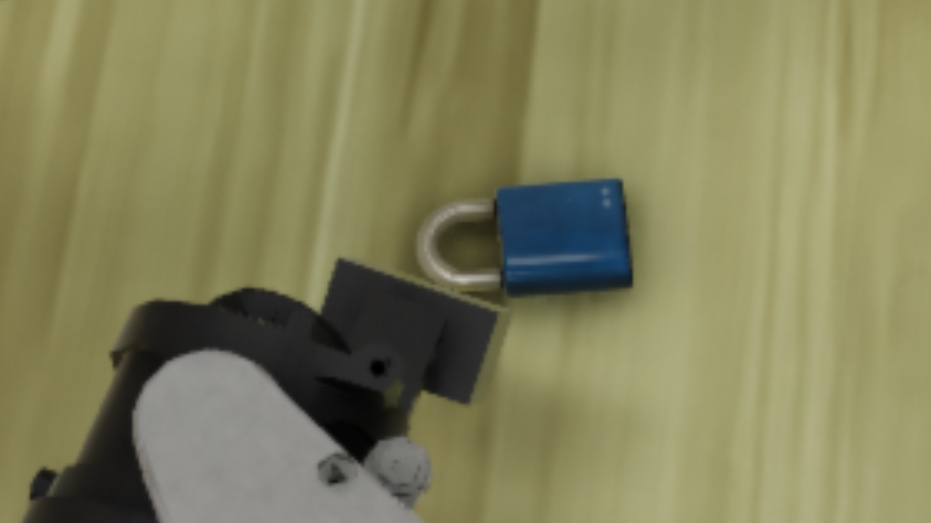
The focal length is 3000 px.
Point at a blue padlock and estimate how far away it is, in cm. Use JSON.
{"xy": [588, 223], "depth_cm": 85.7}
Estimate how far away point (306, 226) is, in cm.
87.9
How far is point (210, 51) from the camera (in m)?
0.909
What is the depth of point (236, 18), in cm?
91.4
